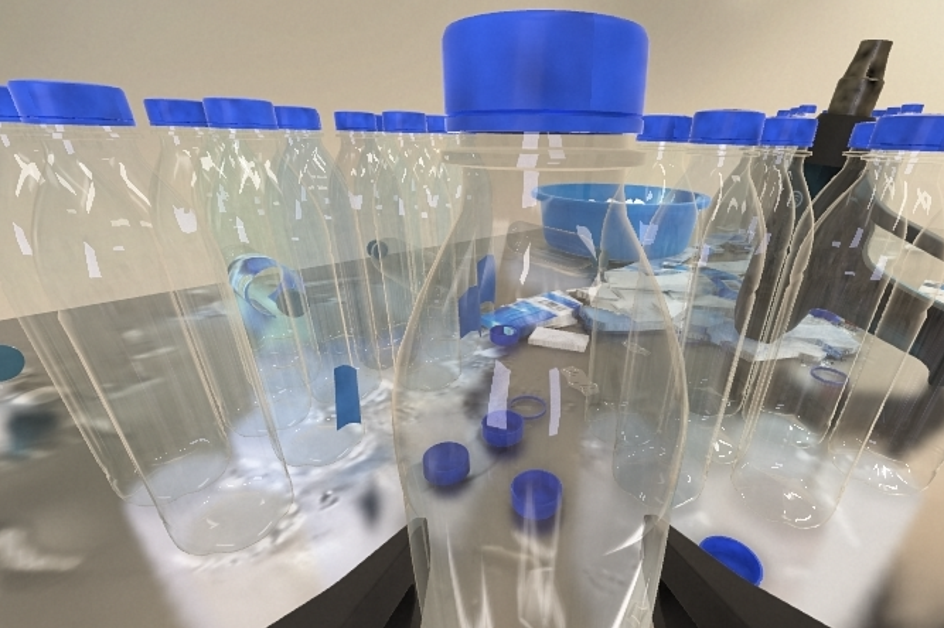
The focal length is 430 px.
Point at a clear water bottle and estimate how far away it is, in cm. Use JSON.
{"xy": [568, 386], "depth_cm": 5.7}
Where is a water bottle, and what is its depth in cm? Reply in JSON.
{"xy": [793, 442], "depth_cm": 21.8}
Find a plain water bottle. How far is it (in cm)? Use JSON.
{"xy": [174, 320], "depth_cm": 16.4}
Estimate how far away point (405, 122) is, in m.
0.275
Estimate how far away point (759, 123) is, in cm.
17.2
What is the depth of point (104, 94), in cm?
14.3
